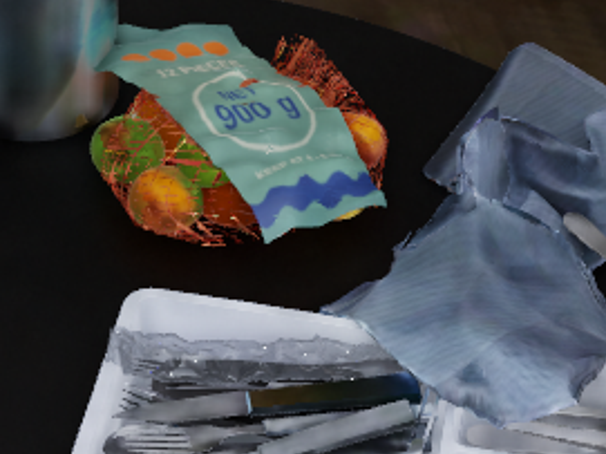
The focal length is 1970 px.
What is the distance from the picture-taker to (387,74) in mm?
1582

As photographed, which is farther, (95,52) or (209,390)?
(95,52)

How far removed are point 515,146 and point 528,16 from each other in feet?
5.034

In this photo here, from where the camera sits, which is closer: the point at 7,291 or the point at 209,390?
the point at 209,390

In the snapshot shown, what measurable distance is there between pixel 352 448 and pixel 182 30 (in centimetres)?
40.7

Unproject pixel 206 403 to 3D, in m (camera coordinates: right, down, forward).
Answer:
(-0.061, 0.113, 1.258)

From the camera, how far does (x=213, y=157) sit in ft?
4.578

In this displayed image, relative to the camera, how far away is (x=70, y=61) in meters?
1.456

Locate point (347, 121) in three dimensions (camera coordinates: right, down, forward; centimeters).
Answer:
(3.3, -7.7, 145.2)

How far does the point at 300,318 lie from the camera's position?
130.4 centimetres

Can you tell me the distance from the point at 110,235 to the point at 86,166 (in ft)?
0.259

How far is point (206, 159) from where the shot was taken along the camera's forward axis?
1.396 meters

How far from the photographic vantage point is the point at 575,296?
4.423 feet

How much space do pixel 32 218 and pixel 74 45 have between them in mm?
130

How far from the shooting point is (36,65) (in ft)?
4.749

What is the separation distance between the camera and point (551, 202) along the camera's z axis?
140.5 cm

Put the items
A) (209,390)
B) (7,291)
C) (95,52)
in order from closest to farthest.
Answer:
(209,390) → (7,291) → (95,52)
